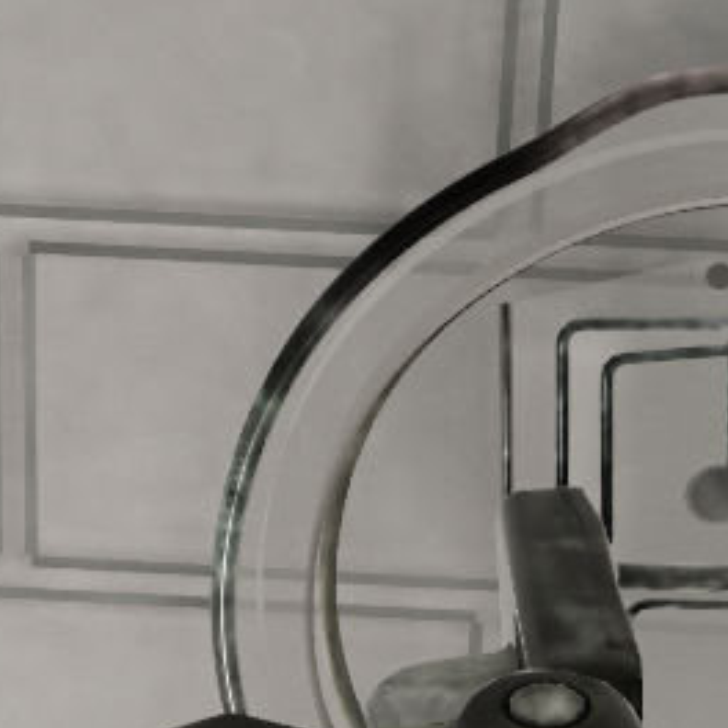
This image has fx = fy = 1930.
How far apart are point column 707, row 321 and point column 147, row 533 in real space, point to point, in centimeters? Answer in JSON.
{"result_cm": 6.5}

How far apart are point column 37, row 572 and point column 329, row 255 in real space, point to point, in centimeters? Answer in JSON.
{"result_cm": 4.5}

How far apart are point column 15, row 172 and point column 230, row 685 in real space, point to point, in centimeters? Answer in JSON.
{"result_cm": 5.4}

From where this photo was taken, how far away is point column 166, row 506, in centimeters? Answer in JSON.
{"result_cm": 19.5}

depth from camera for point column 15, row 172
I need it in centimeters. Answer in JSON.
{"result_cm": 18.4}

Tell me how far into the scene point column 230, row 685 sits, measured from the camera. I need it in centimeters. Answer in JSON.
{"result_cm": 16.6}

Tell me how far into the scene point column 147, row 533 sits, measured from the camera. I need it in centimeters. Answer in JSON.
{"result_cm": 19.6}

